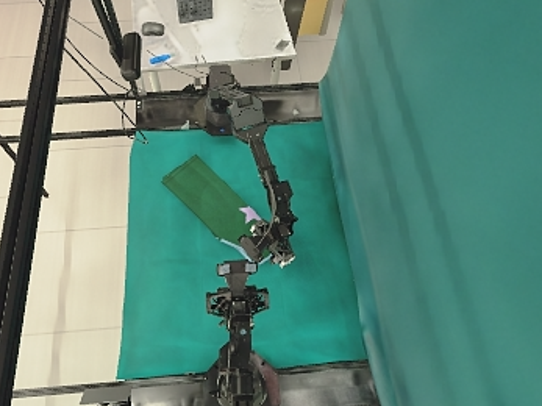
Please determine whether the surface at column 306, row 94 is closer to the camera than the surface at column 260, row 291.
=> no
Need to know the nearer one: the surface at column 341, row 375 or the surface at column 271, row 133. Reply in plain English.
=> Of the surface at column 271, row 133 and the surface at column 341, row 375, the one nearer the lens is the surface at column 341, row 375.
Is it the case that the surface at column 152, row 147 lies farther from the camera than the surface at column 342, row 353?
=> yes
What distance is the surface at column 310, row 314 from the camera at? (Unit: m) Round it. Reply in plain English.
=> In this image, the depth of the surface at column 310, row 314 is roughly 1.4 metres.
